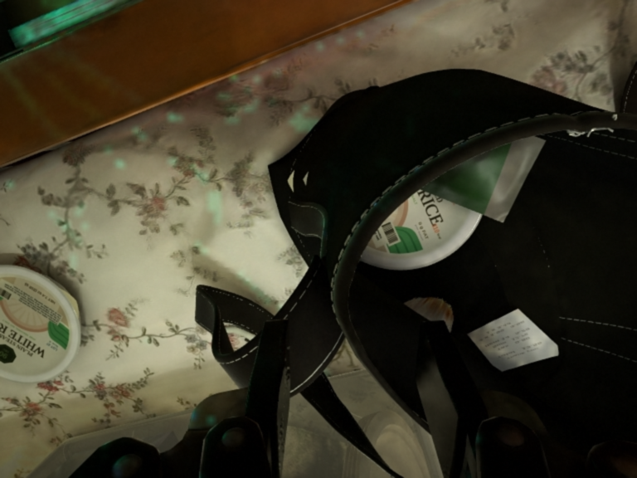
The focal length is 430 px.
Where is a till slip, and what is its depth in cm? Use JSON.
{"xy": [522, 334], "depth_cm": 44.6}
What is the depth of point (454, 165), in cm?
12.9
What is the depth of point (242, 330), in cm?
49.5
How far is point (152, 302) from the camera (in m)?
0.48
